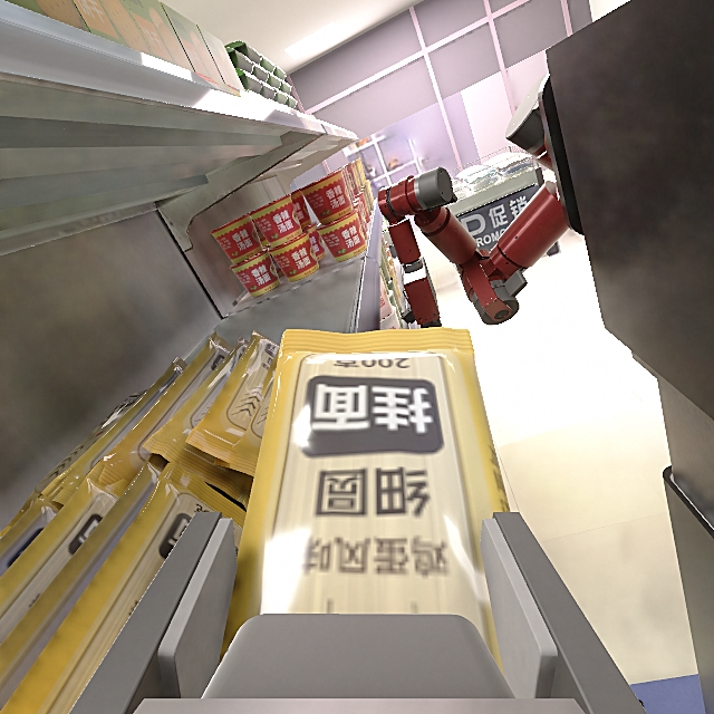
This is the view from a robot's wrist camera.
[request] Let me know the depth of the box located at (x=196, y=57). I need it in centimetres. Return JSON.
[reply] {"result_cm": 37.6}
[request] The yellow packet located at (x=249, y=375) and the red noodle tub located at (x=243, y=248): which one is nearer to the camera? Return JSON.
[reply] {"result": "yellow packet"}
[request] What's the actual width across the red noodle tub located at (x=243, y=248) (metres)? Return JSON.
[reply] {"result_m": 0.094}
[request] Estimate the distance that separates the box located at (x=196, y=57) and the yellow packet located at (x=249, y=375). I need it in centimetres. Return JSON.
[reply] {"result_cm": 28.1}
